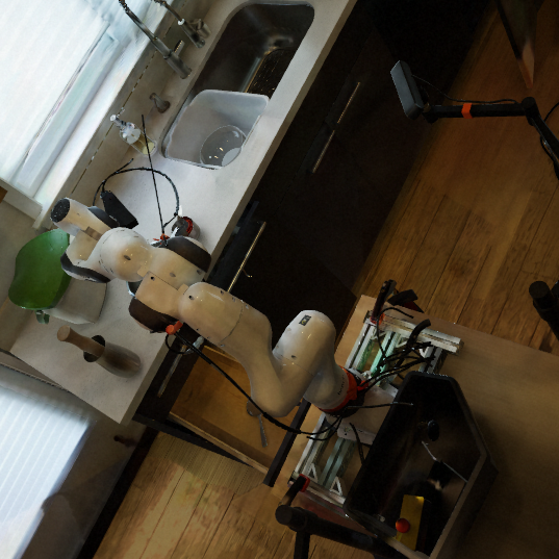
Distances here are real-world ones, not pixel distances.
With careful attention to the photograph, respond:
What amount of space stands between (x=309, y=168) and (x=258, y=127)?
24.9 cm

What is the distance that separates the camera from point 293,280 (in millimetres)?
2437

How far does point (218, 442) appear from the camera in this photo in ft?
6.959

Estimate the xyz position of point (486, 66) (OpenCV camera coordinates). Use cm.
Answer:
(89.5, -92.3, 307.4)

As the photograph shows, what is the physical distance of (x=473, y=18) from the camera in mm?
3068

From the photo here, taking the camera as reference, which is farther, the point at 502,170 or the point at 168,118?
the point at 502,170

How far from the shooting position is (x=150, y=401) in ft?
7.032

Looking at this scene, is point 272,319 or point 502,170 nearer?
point 272,319

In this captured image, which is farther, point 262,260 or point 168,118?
point 168,118

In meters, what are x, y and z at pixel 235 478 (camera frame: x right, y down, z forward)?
(-0.175, 0.793, 2.850)

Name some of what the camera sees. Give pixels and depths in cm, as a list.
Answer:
- glass soap dispenser (131, 129): 239.1 cm
- silver cup (113, 355): 200.9 cm

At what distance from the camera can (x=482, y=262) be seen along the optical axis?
2707mm

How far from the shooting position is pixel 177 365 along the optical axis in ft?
7.189

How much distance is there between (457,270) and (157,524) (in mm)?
1592

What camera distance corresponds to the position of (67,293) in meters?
2.130

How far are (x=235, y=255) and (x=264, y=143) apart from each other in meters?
0.370

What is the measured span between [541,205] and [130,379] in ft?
5.389

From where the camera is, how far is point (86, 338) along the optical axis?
6.404 feet
